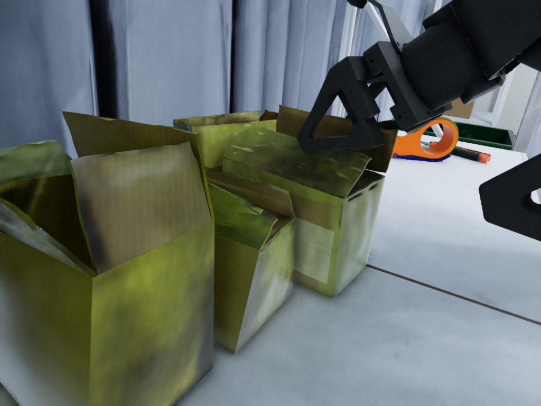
The surface at [60, 138] is farther from the camera than the surface at [145, 218] by 25 cm.
From the lens, the surface at [299, 197] is about 35 cm away.
The distance between the lens and the surface at [193, 324] is 24 cm.
The depth of the surface at [206, 73] is 58 cm.
